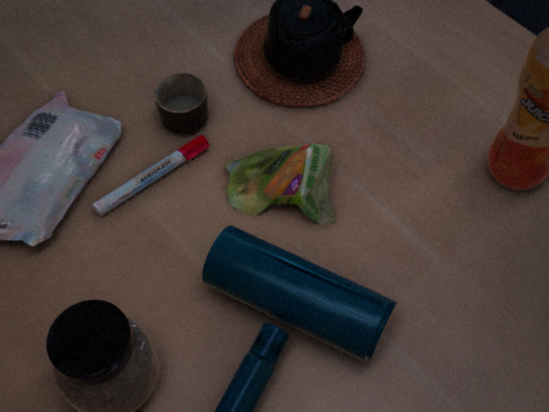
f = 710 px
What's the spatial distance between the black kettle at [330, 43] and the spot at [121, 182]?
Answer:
around 271 mm
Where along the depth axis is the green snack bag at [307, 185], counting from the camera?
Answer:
around 734 mm
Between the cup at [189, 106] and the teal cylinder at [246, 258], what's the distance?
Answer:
around 246 mm
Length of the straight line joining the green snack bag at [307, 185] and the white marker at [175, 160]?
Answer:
around 150 mm
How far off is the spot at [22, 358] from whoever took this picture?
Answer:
around 669 mm
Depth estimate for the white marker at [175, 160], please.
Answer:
around 774 mm
